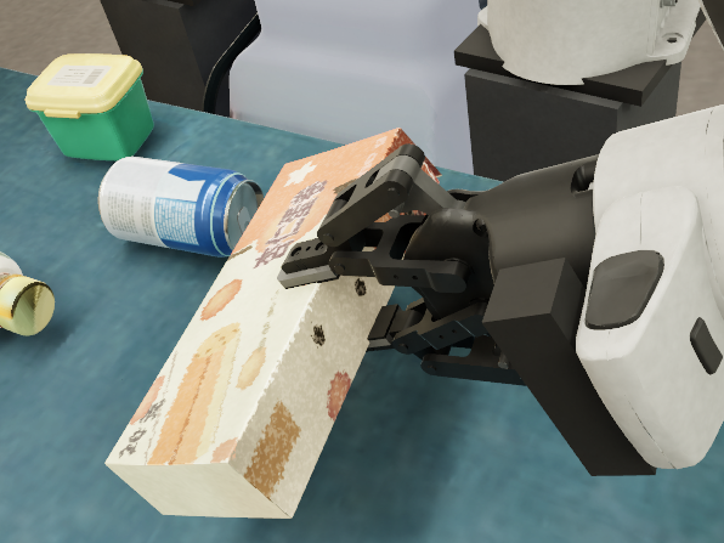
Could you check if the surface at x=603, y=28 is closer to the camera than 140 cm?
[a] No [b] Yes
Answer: [b] Yes
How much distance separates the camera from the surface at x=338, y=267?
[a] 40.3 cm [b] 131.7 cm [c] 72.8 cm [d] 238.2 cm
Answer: [a] 40.3 cm
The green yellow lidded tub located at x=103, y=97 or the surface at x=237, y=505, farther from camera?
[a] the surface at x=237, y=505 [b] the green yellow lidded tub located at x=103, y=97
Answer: [b] the green yellow lidded tub located at x=103, y=97
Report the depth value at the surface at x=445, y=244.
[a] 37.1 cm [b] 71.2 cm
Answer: [a] 37.1 cm
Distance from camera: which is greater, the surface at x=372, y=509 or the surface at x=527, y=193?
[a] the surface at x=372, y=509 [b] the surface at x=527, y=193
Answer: [a] the surface at x=372, y=509
